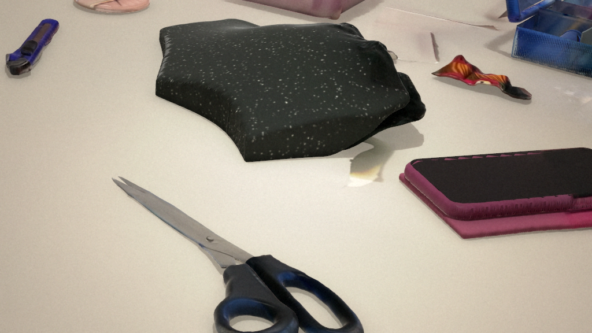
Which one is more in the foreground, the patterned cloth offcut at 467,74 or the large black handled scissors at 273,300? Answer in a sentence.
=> The large black handled scissors are closest.
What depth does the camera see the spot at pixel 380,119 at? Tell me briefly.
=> 80.9 centimetres.
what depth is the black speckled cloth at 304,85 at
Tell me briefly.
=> 82.1 centimetres.
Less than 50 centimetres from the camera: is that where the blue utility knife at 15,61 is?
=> No
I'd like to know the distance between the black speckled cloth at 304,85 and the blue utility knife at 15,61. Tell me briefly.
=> Straight line: 23.4 centimetres.
